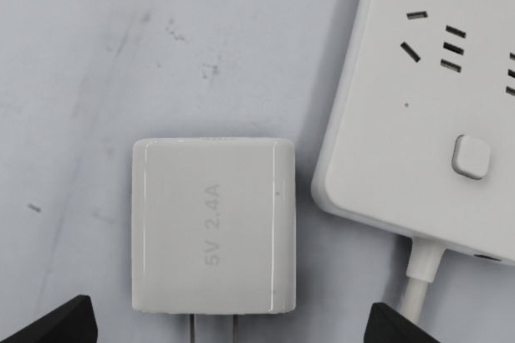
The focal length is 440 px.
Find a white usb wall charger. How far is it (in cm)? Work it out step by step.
Location: (220, 210)
Edges: (214, 138), (214, 314)
Span in the image = 314 − 138 = 176 px
True span ≈ 4.9 cm
Distance = focal length × true span ÷ span in the image = 440 × 4.9 ÷ 176 = 12.2 cm
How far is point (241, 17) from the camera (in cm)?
15.6
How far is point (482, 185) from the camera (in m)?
0.121
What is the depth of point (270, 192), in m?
0.121
